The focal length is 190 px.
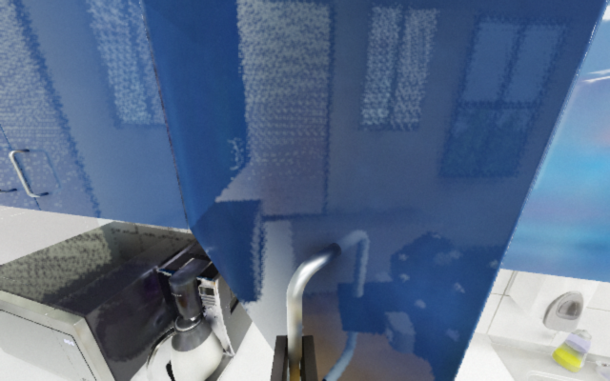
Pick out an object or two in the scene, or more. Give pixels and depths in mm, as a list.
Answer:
- steel coffee carafe (188, 342): 560 mm
- dish soap bottle (574, 349): 623 mm

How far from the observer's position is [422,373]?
7.0 cm

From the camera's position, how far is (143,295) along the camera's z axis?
0.60 metres

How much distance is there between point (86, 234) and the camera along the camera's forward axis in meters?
0.81

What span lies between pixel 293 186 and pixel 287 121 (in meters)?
0.03

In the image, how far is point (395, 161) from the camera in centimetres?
6.1

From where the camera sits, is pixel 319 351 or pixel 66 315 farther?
pixel 66 315

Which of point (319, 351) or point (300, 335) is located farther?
point (319, 351)

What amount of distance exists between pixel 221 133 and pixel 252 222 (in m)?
0.08

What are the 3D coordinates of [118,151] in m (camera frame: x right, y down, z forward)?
(-0.368, -0.076, 0.373)

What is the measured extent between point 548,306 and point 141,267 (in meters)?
1.29

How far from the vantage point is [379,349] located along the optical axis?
0.08 metres

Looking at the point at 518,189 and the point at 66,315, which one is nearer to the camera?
the point at 518,189

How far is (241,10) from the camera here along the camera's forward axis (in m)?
0.10

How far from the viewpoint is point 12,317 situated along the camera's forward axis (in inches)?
20.67

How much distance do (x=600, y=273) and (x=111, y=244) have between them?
128.3cm

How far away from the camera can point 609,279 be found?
268 millimetres

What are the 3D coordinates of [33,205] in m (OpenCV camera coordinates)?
(-0.687, 0.037, 0.479)
